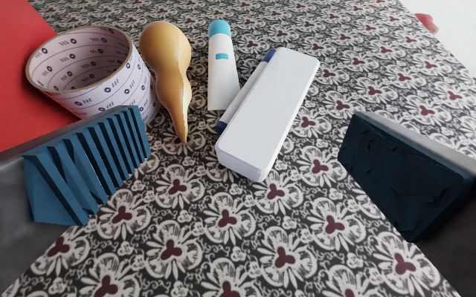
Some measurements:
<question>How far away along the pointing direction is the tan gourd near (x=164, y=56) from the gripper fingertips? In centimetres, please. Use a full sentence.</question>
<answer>In the gripper's forward direction, the gap from the tips to the tan gourd near (x=164, y=56) measures 11.3 centimetres.</answer>
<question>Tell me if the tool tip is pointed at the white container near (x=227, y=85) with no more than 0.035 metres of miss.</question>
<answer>yes</answer>
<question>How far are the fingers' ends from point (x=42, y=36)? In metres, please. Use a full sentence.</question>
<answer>Distance from the claw tips to point (x=42, y=36) is estimated at 0.224 metres.</answer>
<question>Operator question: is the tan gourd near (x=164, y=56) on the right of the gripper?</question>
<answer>no</answer>
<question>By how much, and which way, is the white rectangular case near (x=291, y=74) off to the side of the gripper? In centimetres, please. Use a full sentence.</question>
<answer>The lateral shift required before the jaws line up with the white rectangular case near (x=291, y=74) is 4.5 centimetres right.</answer>
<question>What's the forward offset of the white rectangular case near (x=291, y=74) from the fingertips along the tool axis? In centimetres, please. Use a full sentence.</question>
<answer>For the fingertips to be even with the white rectangular case near (x=291, y=74), the arm must advance 11.3 centimetres.</answer>
